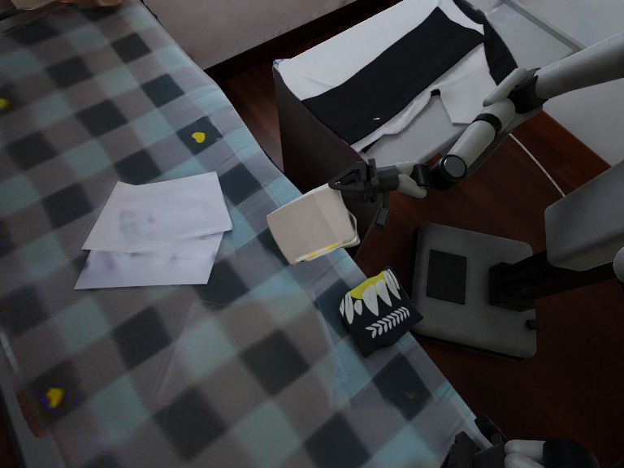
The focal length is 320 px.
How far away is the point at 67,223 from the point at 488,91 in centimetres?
123.1

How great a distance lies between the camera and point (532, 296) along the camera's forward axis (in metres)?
1.111

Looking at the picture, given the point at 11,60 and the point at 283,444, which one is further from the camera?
the point at 11,60

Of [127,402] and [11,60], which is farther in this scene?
[11,60]

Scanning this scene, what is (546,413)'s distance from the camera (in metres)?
1.263

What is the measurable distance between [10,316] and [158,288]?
34.2 cm

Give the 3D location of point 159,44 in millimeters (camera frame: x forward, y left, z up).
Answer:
(1101, 532, 663)

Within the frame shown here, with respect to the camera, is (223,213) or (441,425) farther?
(223,213)

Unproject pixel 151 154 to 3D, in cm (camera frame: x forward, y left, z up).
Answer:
(93.6, 47.7, 23.5)

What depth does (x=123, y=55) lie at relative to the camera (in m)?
1.058

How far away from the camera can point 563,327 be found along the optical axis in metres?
1.391

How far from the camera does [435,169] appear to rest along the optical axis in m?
0.675

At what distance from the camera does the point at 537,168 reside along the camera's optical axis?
66.98 inches

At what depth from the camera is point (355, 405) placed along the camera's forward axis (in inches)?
27.18

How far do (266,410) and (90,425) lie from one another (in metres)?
0.366

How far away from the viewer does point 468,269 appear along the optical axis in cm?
127.5

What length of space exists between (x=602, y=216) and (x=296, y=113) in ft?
2.598
